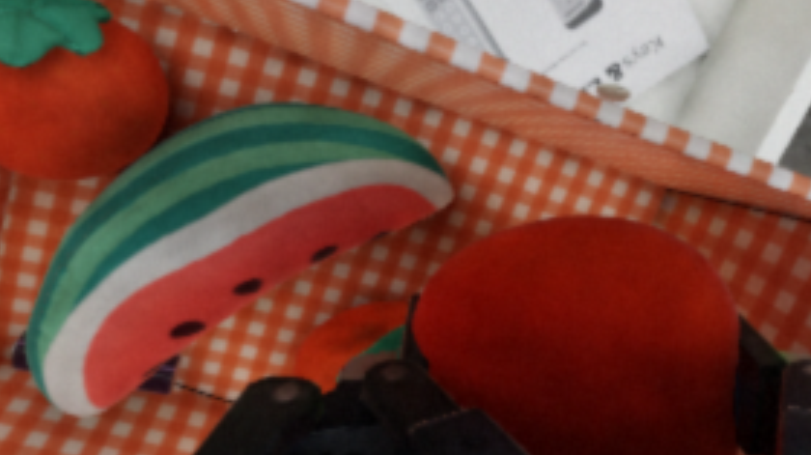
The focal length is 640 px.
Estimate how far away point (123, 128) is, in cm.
17.1
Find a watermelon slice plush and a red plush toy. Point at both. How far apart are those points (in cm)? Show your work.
Watermelon slice plush: pixel (201, 259), depth ~ 16.5 cm
Red plush toy: pixel (50, 111), depth ~ 15.7 cm
Offset in the image plane ~ 5.0 cm
Depth offset = 16.5 - 15.7 = 0.8 cm
Total distance = sqrt(offset in the image plane**2 + depth offset**2) = sqrt(5.0**2 + 0.8**2) = 5.1 cm
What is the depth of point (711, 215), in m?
0.22
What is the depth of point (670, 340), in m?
0.12
